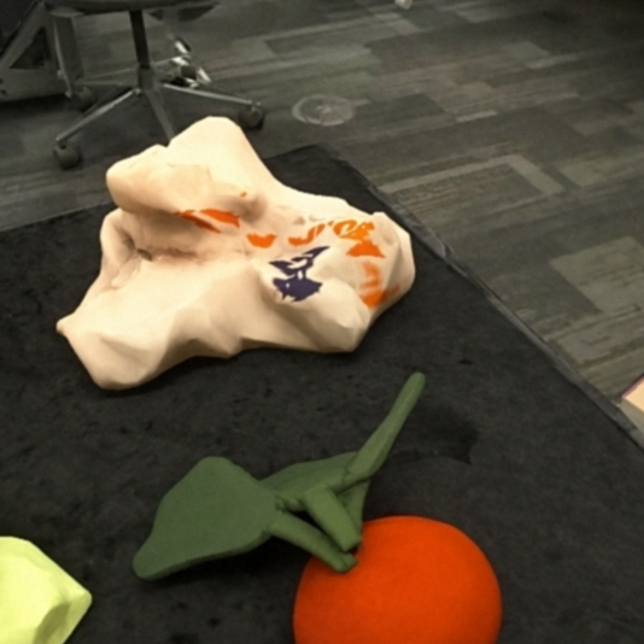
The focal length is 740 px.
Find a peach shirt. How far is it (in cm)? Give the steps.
Pixel: (203, 218)
Opposite edges: (206, 118), (244, 349)
Size in the image = sqrt((244 - 206)**2 + (349 - 118)**2) = 234 px
Physical size ~ 14.1 cm
Depth = focal length * physical size / size in the image = 740 * 14.1 / 234 = 44.6 cm
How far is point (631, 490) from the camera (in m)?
0.38
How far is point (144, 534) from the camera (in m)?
0.35
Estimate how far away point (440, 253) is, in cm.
52.4
